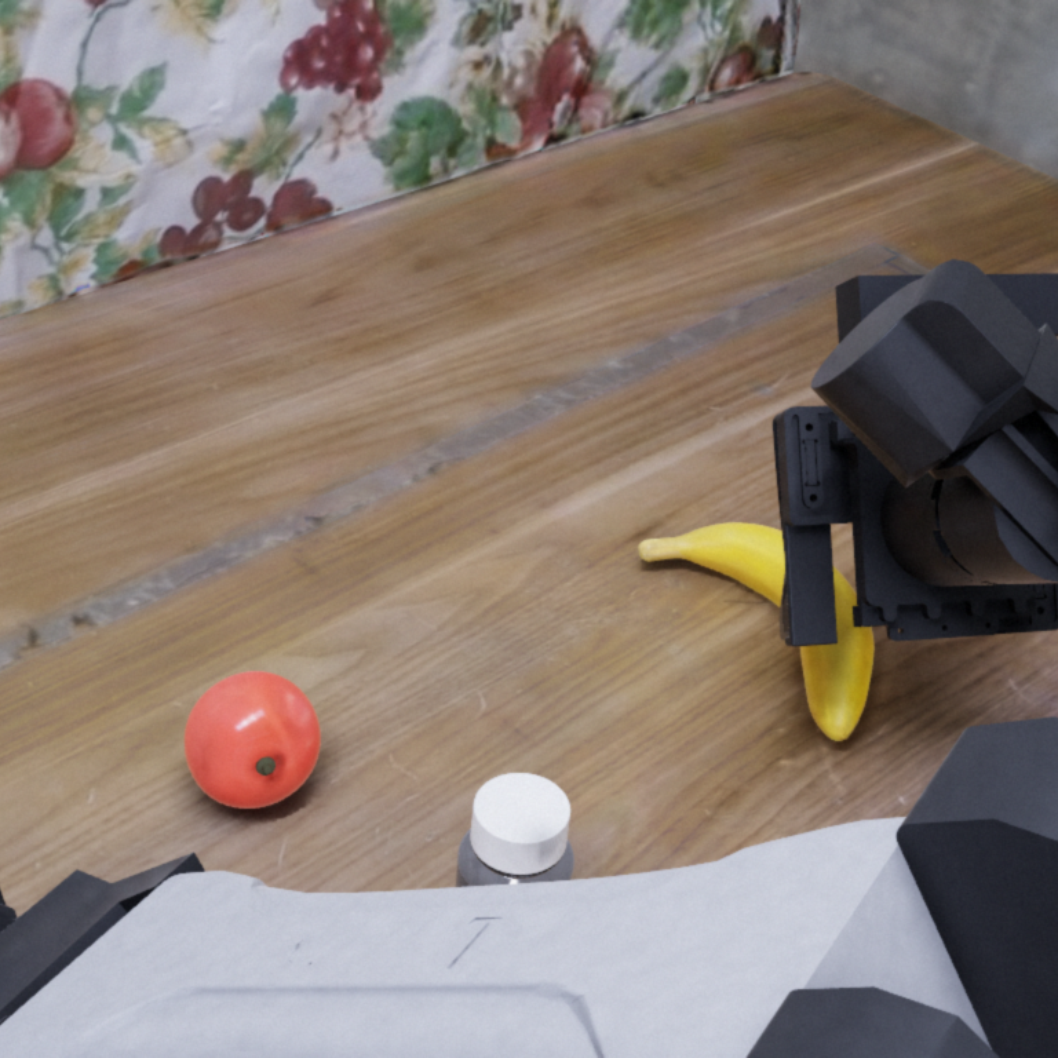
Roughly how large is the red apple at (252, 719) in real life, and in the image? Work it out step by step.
Physical size ≈ 5.8 cm
Endpoints: (252, 671), (252, 808)
Apparent size = 808 − 671 = 137 px
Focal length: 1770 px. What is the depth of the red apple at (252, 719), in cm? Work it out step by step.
Distance from the camera = focal length × physical size / apparent size = 1770 × 5.8 / 137 = 74.9 cm
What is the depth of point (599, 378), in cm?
108.5
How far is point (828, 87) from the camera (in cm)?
150.3
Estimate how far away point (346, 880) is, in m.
0.741
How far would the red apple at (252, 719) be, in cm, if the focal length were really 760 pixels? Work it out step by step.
Distance from the camera = focal length × physical size / apparent size = 760 × 5.8 / 137 = 32.2 cm
